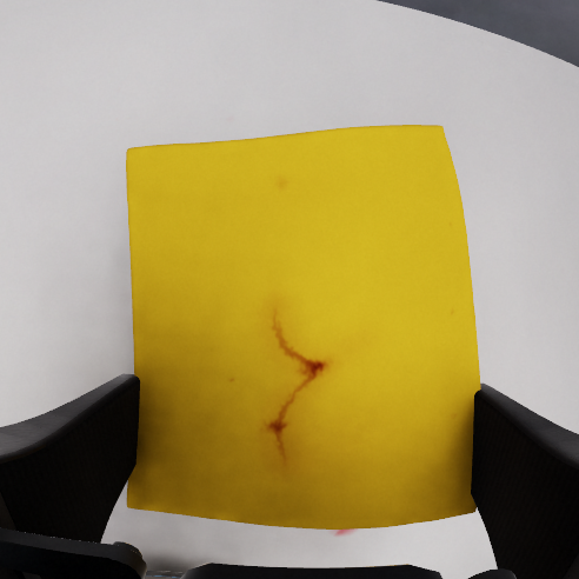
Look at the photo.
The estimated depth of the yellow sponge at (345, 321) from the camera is 115 millimetres.
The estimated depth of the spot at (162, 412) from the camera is 115 millimetres.
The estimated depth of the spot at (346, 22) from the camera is 231 millimetres.
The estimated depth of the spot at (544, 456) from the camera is 73 millimetres.
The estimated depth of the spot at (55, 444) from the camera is 73 millimetres.
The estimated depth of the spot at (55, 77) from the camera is 244 millimetres.
